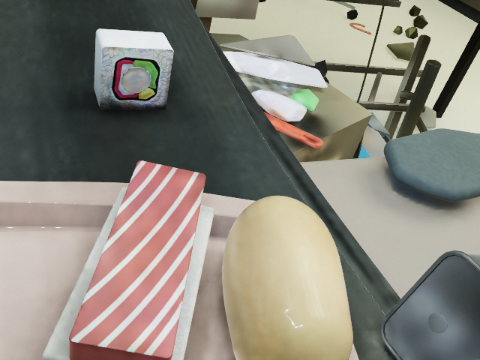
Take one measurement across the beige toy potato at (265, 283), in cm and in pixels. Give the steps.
Actual size ≈ 3.9 cm
Endpoints: (222, 290), (343, 273)
Size in pixels = √((343 - 222)² + (290 - 273)²) = 122 px
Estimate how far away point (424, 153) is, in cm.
65.2
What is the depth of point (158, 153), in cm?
24.1
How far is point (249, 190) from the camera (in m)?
0.234
